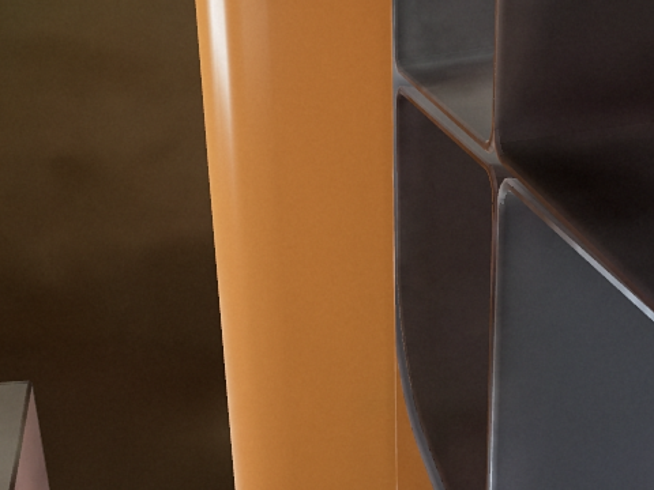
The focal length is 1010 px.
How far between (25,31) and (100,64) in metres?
0.030

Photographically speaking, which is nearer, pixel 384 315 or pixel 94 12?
pixel 384 315

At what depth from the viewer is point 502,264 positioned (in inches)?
8.02

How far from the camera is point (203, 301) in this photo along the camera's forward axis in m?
0.452

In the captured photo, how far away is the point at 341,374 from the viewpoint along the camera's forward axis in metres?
0.104

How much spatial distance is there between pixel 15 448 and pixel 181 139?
13.8cm

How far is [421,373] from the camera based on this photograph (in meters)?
0.306

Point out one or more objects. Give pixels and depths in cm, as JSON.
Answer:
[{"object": "container", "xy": [447, 46], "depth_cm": 29.0}]

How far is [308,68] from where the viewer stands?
93mm

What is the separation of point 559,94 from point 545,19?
1.5cm

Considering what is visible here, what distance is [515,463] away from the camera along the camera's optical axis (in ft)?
0.720

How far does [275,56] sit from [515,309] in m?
0.126

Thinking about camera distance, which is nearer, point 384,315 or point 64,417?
point 384,315

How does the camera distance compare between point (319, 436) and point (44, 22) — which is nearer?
point (319, 436)

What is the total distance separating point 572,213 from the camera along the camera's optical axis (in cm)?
16.4

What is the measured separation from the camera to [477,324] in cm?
31.2

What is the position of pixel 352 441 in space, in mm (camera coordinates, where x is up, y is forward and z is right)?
(-21, 107, 3)

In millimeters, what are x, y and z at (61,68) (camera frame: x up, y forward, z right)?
(70, 403, -105)
